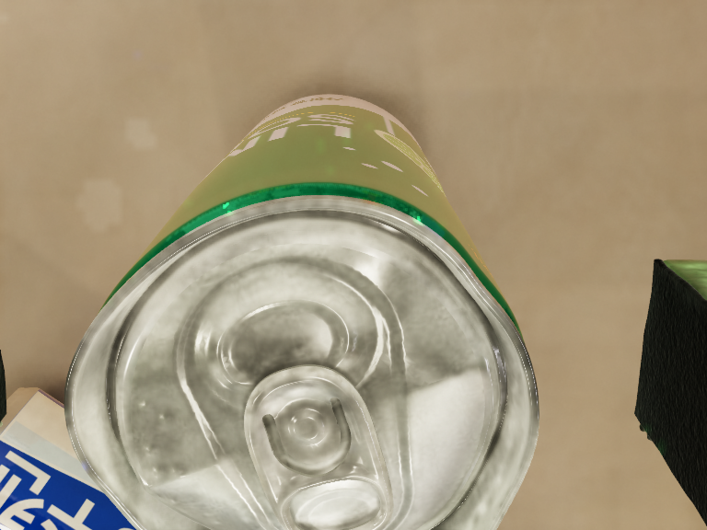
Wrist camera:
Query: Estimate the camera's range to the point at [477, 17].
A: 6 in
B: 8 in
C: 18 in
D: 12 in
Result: B
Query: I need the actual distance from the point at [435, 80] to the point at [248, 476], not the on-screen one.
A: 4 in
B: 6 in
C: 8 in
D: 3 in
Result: B
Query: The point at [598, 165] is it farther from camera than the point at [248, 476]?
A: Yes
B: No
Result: A
